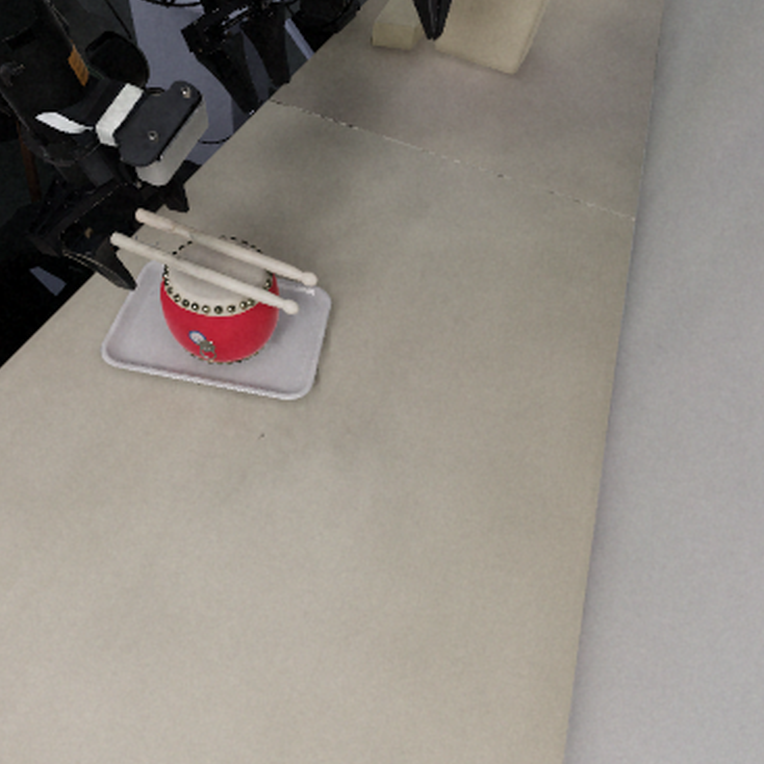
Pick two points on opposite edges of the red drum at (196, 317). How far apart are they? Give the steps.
Physical size ≈ 12.4 cm
Endpoints: (160, 303), (263, 343)
Size in the image = √((263 - 160)² + (343 - 303)²) = 110 px
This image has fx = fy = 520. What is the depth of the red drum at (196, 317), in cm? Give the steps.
Depth = focal length · physical size / size in the image = 520 · 12.4 / 110 = 58.6 cm
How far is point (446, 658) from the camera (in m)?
0.493
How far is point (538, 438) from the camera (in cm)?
64.0
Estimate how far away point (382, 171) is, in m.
0.906
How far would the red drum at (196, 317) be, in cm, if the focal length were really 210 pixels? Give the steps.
Depth = focal length · physical size / size in the image = 210 · 12.4 / 110 = 23.7 cm
